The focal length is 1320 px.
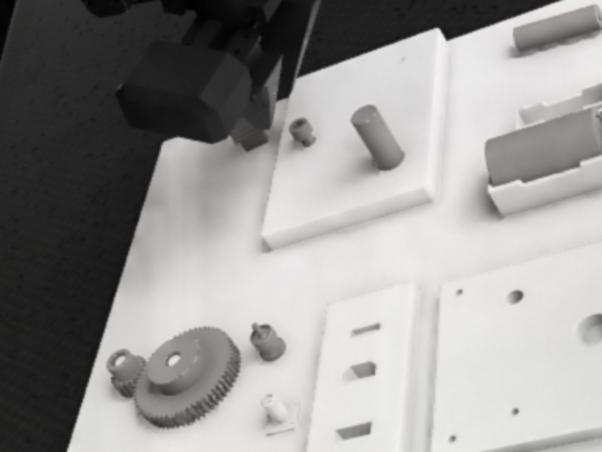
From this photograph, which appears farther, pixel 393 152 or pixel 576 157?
pixel 393 152

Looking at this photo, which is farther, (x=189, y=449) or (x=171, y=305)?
(x=171, y=305)

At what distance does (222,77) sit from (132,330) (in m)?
0.191

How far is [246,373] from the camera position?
2.299 feet

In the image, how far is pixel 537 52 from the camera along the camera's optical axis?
0.779 metres

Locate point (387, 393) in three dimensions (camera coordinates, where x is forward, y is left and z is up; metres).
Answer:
(0.627, -0.041, -0.079)

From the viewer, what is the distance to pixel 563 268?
62.9 cm

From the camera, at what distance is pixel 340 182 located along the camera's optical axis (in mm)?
758

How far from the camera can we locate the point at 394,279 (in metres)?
0.696

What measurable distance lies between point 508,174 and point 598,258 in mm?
73

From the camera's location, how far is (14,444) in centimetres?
76.7

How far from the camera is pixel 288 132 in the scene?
0.823 metres

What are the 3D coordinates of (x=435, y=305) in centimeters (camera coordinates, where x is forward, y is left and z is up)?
(66.7, -6.7, -4.0)

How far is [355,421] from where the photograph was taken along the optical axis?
0.624 meters

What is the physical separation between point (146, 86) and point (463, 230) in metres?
0.182

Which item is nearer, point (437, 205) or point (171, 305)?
point (437, 205)

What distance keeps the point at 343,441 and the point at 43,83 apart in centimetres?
58.6
